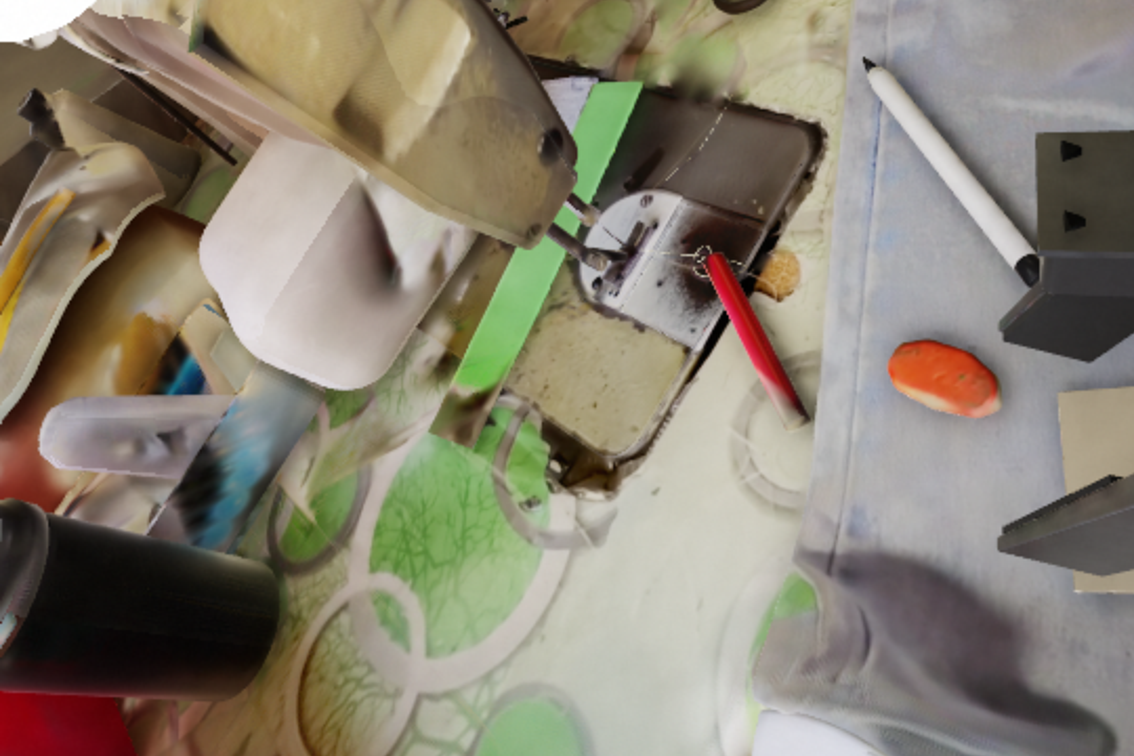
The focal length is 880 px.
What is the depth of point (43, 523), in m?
0.374
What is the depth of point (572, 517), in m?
0.380
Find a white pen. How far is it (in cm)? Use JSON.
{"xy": [960, 175], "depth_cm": 33.5}
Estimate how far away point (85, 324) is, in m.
0.541
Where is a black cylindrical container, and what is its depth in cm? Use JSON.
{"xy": [82, 605], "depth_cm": 37.1}
